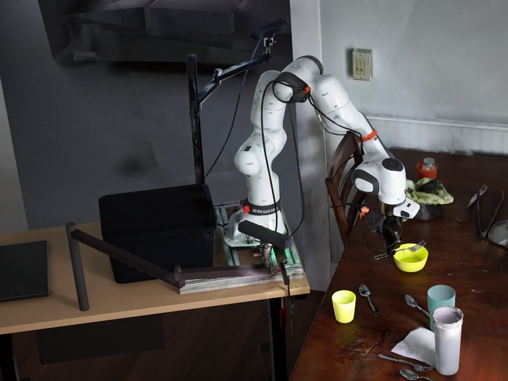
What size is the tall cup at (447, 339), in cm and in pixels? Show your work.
Real span: about 21.4 cm
Opposite edges: (447, 306), (447, 375)
Apparent span = 375 - 306 = 69 px
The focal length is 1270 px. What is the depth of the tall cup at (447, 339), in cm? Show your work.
Depth = focal length * real span / apparent span = 1270 * 21.4 / 69 = 393.9 cm
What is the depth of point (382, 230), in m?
4.269
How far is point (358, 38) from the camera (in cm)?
490.5
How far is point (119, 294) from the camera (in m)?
4.268
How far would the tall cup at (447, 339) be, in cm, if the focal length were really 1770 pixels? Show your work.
Depth = focal length * real span / apparent span = 1770 * 21.4 / 69 = 549.0 cm
